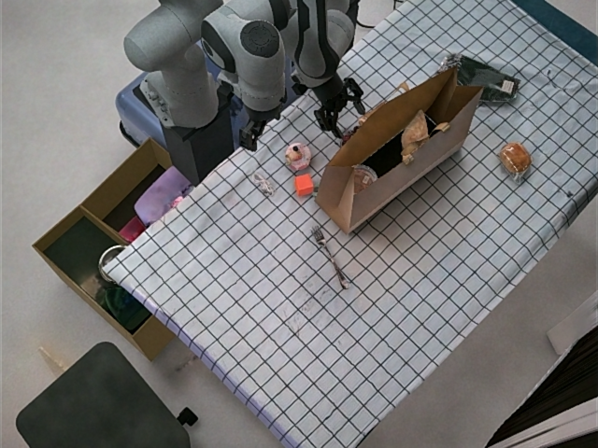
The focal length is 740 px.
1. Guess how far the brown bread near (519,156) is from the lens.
1.90 m
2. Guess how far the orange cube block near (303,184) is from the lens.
1.87 m
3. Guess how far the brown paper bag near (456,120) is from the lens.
1.73 m
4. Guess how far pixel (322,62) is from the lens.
1.62 m
